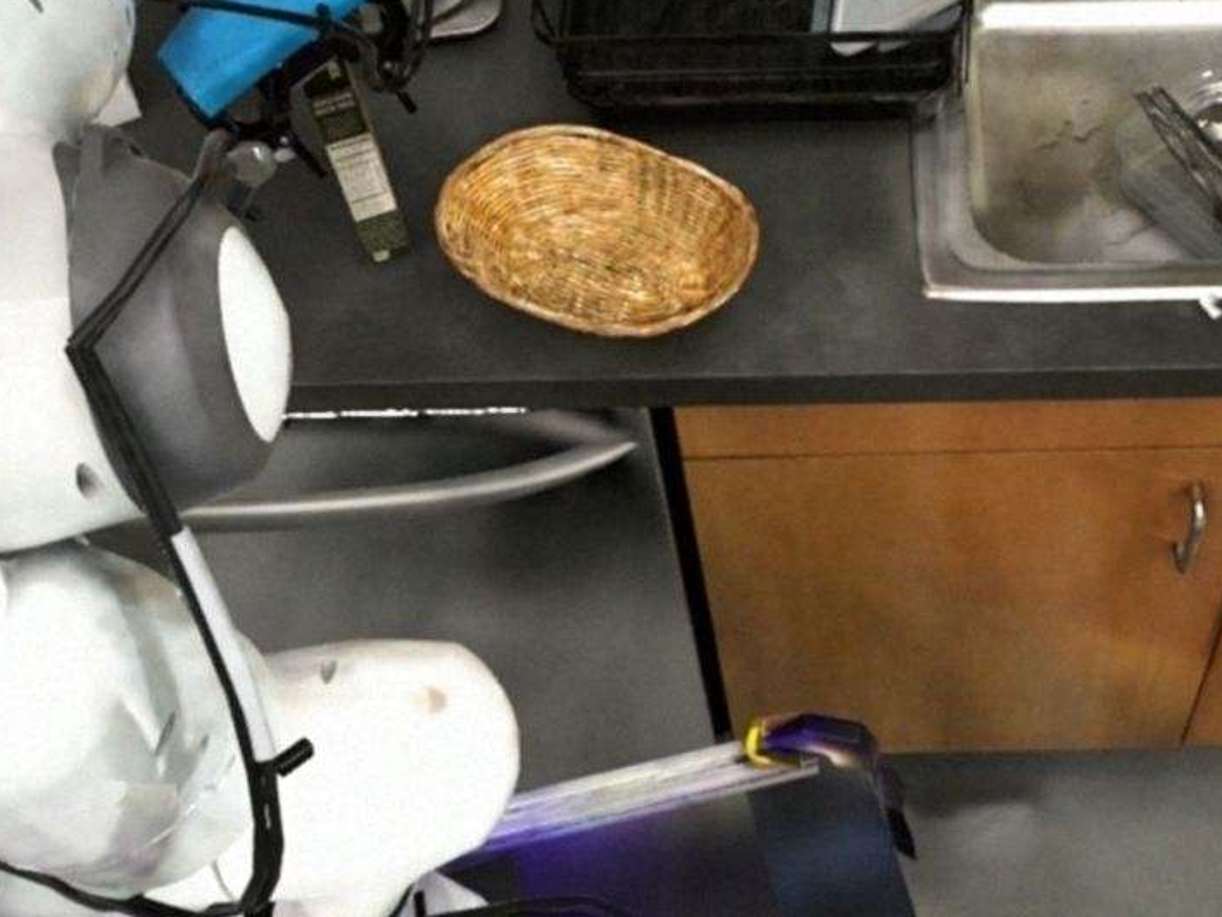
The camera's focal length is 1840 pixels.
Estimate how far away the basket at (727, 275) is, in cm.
133.3
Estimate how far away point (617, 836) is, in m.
1.17
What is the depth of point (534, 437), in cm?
132.4
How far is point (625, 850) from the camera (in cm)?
116.2
